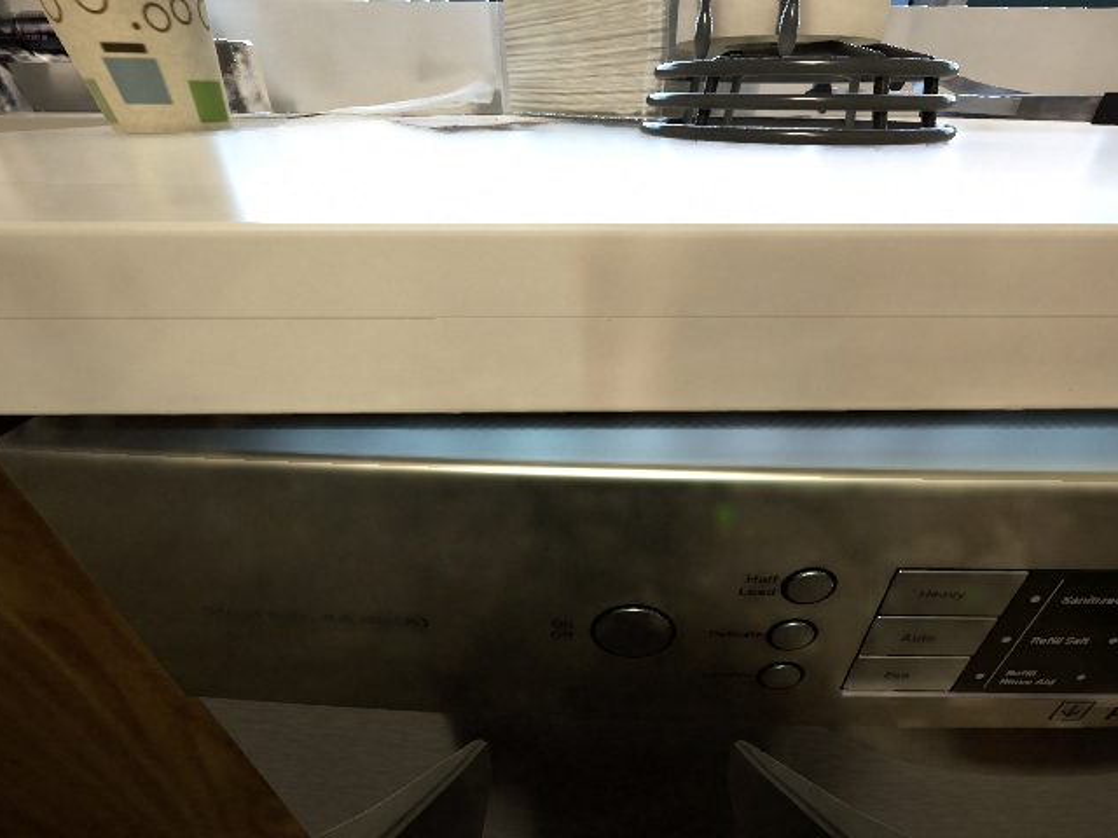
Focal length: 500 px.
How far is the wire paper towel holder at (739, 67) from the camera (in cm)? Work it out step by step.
Real size ~ 14.0 cm
Edge pixels: (655, 69), (955, 76)
Size in pixels = sqrt((955 - 655)**2 + (76 - 69)**2) = 300 px
Depth = focal length * real size / size in pixels = 500 * 14.0 / 300 = 23.3 cm
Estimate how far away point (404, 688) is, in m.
0.15
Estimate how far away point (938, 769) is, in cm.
17.4
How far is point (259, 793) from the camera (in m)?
0.23
